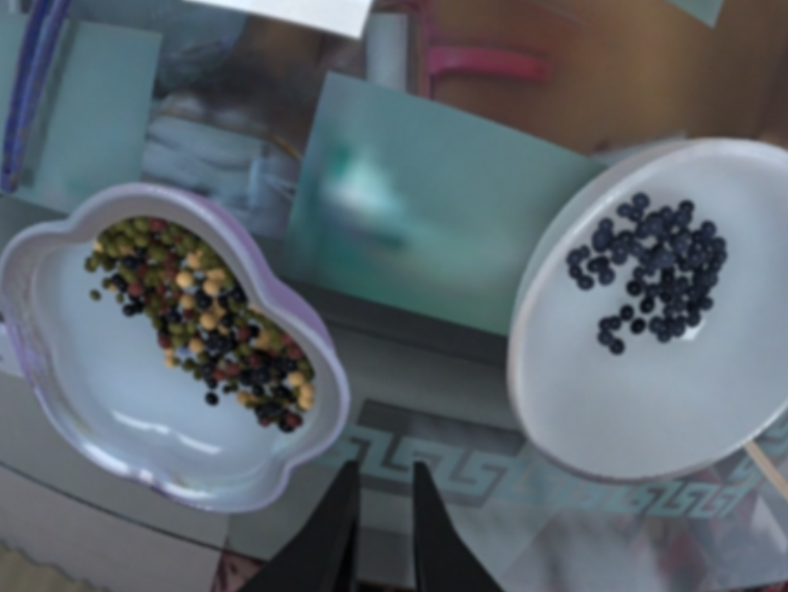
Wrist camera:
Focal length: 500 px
how much further does the gripper need to advance to be level with the purple tweezers @ <18, 144>
[1] 6.4 cm [2] 12.5 cm
Answer:
[1]
How far does the hand need to go straight ahead to be even with the mixed beans @ <133, 259>?
[1] 5.0 cm [2] 3.0 cm [3] 1.8 cm
Answer:
[1]
How far off is point <526, 380> from the hand's fingertips?
[1] 5.3 cm [2] 10.6 cm
Answer:
[1]
